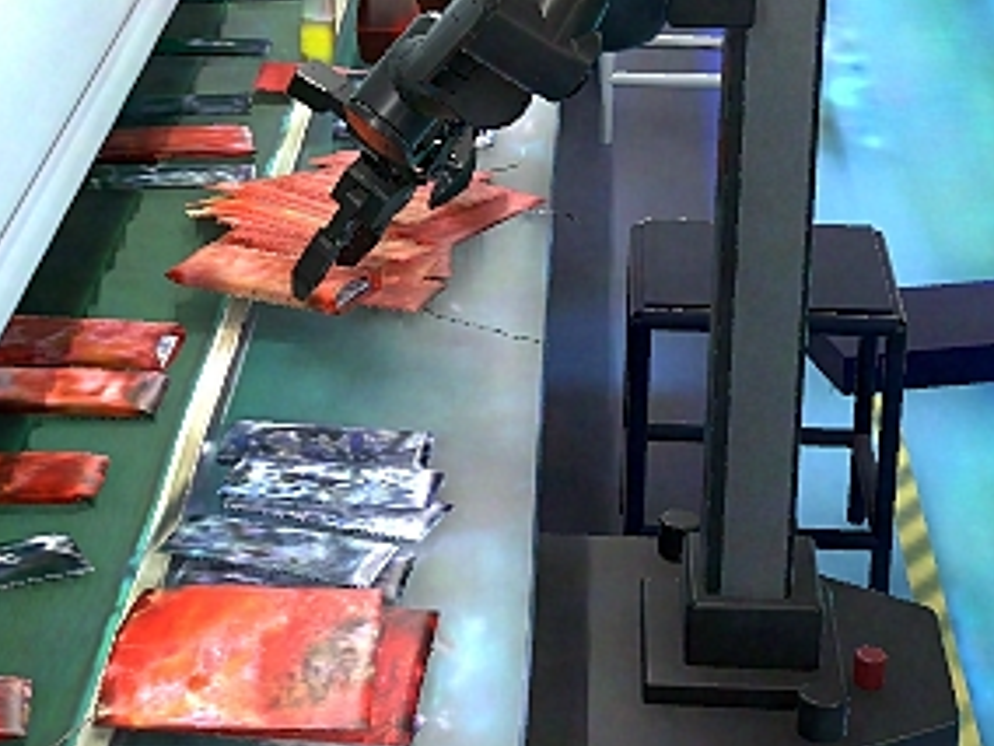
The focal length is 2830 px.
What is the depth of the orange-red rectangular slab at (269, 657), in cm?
223.0
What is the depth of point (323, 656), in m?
2.237
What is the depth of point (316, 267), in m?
2.818
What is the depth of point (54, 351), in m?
2.835
